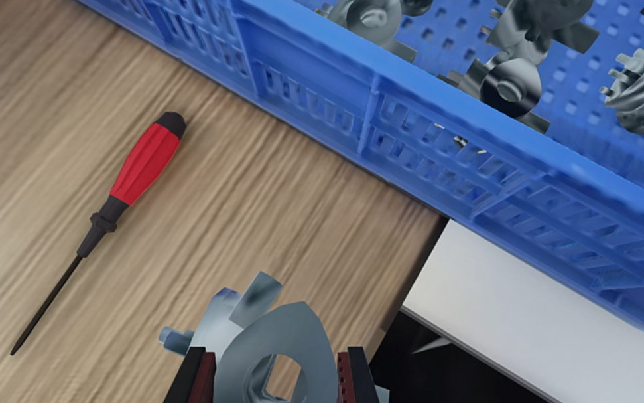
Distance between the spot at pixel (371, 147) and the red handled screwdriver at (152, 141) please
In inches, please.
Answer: 6 in
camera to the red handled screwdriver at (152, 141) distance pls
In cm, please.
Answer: 32 cm
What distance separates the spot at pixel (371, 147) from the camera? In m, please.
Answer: 0.33 m
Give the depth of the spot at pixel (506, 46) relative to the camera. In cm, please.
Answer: 35 cm
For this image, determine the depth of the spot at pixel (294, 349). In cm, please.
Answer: 13 cm
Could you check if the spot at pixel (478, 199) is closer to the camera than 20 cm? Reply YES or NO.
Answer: NO
